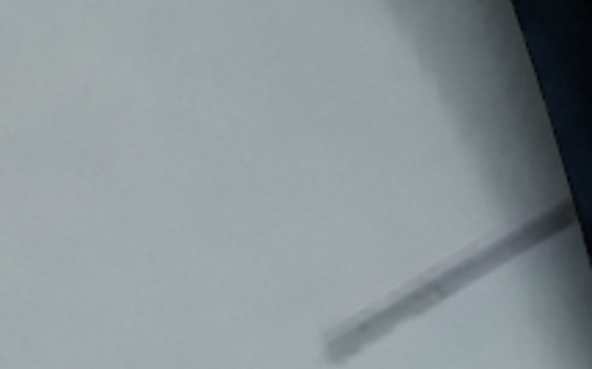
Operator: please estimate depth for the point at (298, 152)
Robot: 0.162 meters.
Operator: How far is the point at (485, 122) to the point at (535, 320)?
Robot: 0.030 meters.
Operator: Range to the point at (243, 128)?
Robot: 0.161 meters.
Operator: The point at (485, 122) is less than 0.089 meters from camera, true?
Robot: Nope.
